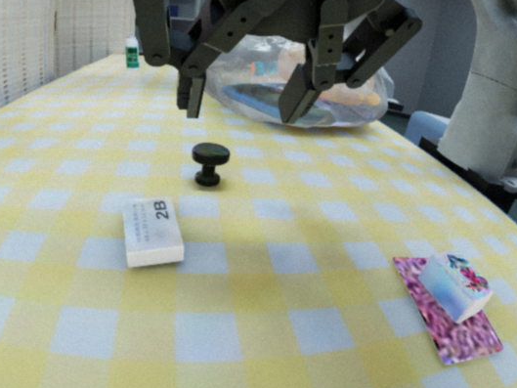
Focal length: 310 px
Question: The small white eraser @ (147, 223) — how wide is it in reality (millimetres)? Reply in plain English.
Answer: Maybe 31 millimetres.

